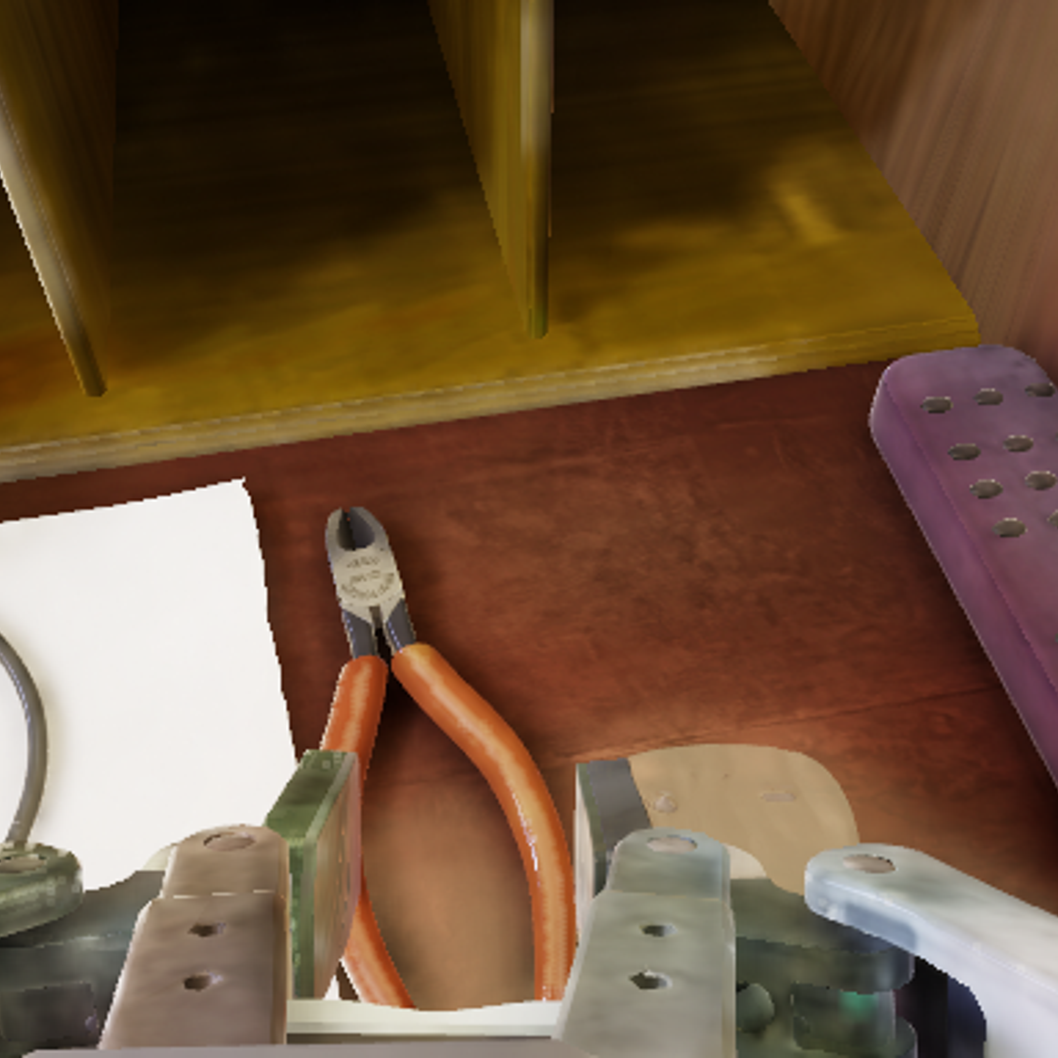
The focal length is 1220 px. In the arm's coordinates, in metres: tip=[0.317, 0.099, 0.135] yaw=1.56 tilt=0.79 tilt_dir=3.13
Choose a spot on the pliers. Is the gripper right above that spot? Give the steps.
Pliers: pixel (354, 541)
Where the gripper would land: (480, 1002)
Gap right in the picture ≈ -0.032 m
Gap up in the picture ≈ 0.108 m
Picture right, in the arm's axes = (cos(yaw), sin(yaw)) = (cos(1.56), sin(1.56)) = (0.011, 1.000)
Picture up, in the arm's axes = (-sin(yaw), cos(yaw)) = (-1.000, 0.011)
Move = gap right * picture right + gap up * picture up = -0.032 * (0.011, 1.000) + 0.108 * (-1.000, 0.011) = (-0.108, -0.031) m
New position = tip + move = (0.317, 0.099) + (-0.108, -0.031) = (0.209, 0.068) m
Distance to move = sqrt((-0.108)^2 + (-0.031)^2) = 0.112 m
Lined up (within 0.02 m)? 0.112 >= 0.02, so no
